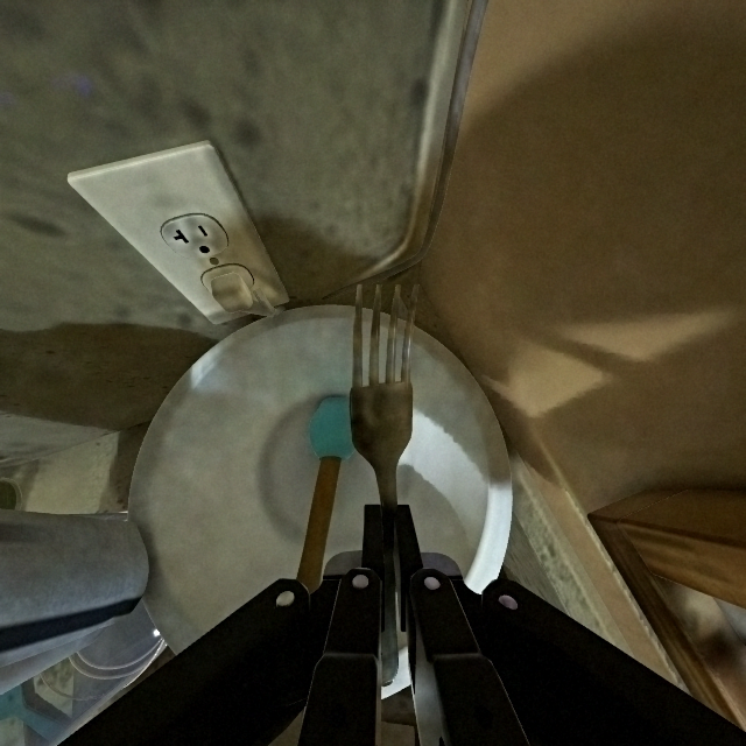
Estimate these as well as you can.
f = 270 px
Operator: How much left-right adjustment before the fingers are lined up with the teal spatula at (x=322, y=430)? In cm, please. Answer in a sentence.
Robot: The lateral shift required before the jaws line up with the teal spatula is 6.1 cm left.
Operator: fingertips to the teal spatula, forward component along the approach axis only? In cm, please. Answer in a sentence.
Robot: Depth-wise, along the approach, the teal spatula lies in front of the fingers by 17.3 cm.
